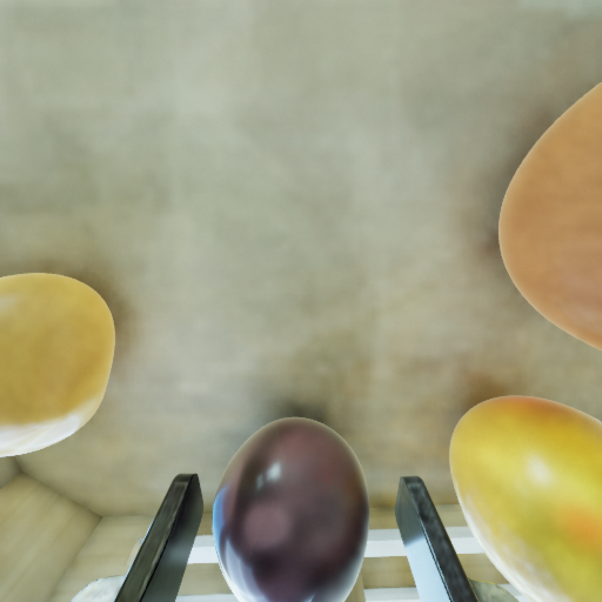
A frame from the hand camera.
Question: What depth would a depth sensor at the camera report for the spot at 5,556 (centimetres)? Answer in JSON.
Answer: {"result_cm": 10}

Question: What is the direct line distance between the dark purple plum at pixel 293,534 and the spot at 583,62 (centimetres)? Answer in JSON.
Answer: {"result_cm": 16}

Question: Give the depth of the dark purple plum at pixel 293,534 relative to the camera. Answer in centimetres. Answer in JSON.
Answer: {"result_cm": 7}

